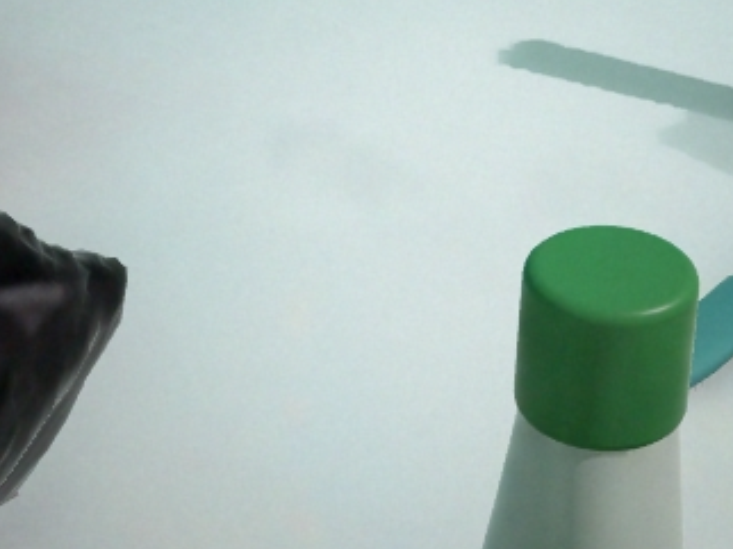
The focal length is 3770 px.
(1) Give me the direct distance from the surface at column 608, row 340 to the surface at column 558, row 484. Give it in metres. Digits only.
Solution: 0.024
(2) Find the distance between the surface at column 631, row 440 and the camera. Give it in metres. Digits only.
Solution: 0.486
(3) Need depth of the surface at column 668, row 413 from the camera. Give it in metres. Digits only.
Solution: 0.487
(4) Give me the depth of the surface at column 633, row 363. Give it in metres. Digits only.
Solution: 0.479
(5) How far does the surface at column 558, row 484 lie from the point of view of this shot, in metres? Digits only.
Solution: 0.491
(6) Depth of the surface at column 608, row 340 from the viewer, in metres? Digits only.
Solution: 0.477
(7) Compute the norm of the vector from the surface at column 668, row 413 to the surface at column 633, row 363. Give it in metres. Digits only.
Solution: 0.011
